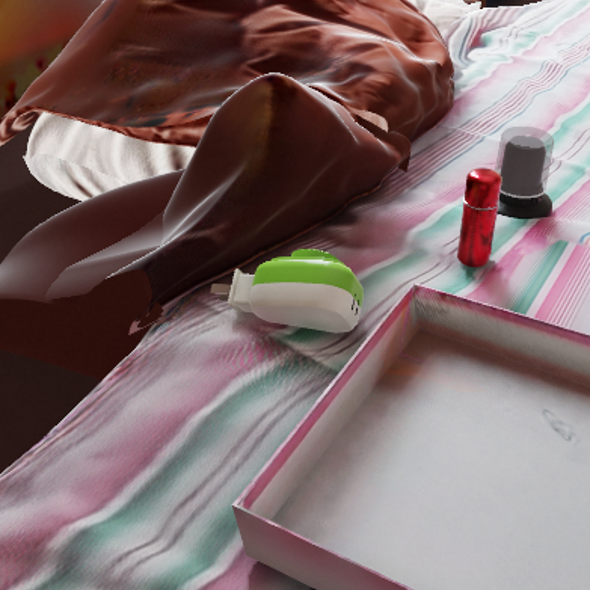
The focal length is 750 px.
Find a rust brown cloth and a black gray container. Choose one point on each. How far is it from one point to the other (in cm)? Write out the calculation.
Rust brown cloth: pixel (239, 187), depth ≈ 50.8 cm
Black gray container: pixel (515, 159), depth ≈ 57.9 cm
Offset in the image plane ≈ 20.5 cm
Depth offset = 57.9 - 50.8 = 7.1 cm
Total distance = sqrt(offset in the image plane^2 + depth offset^2) = sqrt(20.5^2 + 7.1^2) = 21.7 cm
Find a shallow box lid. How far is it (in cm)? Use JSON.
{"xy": [528, 468], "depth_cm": 38.8}
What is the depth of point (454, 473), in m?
0.383
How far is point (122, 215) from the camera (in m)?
0.618
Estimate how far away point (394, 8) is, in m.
0.819
